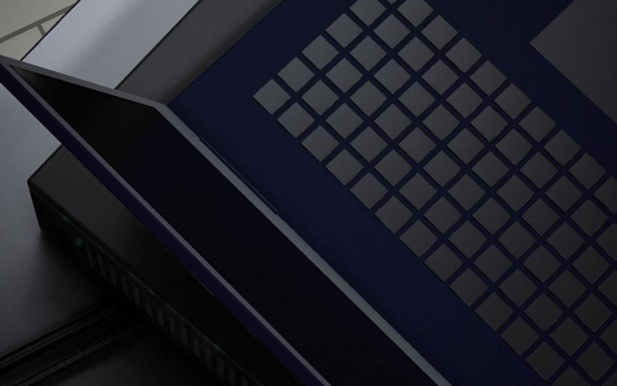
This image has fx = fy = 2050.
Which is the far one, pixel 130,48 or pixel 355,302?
I think pixel 130,48.

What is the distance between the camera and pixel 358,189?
About 1.123 m.

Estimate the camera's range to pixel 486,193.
Its depth is about 1.126 m.

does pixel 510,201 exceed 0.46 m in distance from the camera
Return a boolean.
true

